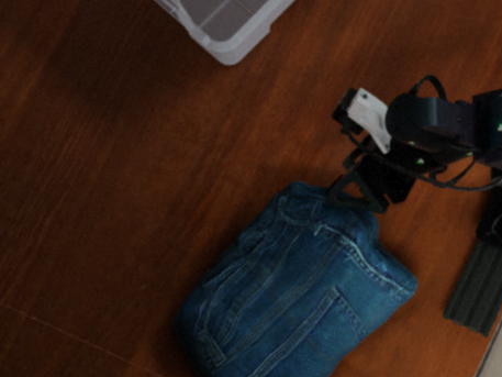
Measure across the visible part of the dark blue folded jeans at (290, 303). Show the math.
Real span ≈ 19.5 cm
Endpoints: (232, 243), (342, 357)
Apparent span = sqrt((342 - 232)^2 + (357 - 243)^2) = 158 px
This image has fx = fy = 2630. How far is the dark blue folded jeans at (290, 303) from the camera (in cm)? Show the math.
Distance = focal length * real span / apparent span = 2630 * 19.5 / 158 = 324.6 cm
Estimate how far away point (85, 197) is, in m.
3.285
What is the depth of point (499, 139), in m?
3.007
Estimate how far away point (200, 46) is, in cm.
334.0
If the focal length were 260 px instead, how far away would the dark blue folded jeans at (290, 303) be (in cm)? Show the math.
Distance = focal length * real span / apparent span = 260 * 19.5 / 158 = 32.1 cm
